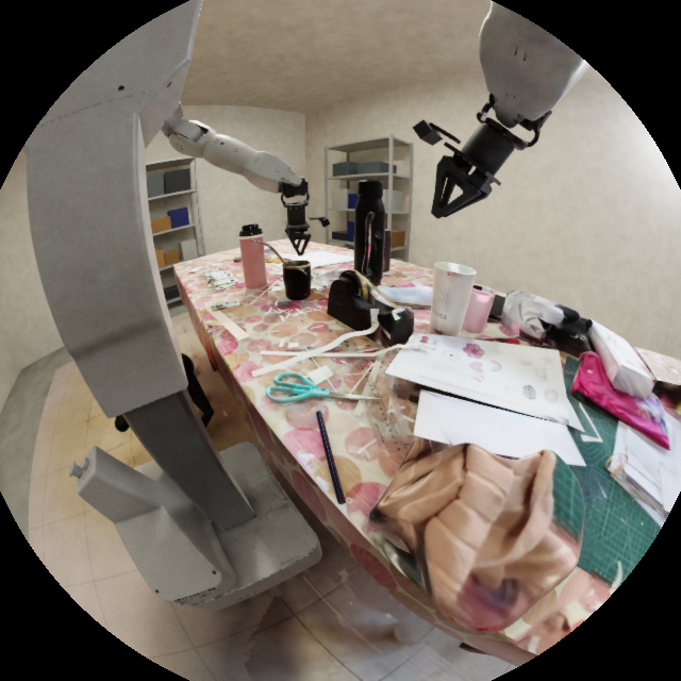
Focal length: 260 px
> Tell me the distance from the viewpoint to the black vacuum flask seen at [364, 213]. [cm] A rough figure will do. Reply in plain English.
Close to 65 centimetres.
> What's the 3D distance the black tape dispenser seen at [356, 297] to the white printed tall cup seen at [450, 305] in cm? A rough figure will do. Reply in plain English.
The distance is about 19 centimetres.
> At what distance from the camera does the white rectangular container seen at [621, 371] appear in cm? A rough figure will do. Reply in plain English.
The camera is 28 centimetres from the white rectangular container seen at [621, 371].
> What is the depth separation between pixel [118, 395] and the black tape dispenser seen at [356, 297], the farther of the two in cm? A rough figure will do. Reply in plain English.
25 centimetres farther.
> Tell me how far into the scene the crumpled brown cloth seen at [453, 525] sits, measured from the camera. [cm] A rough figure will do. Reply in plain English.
It's roughly 15 centimetres from the lens.
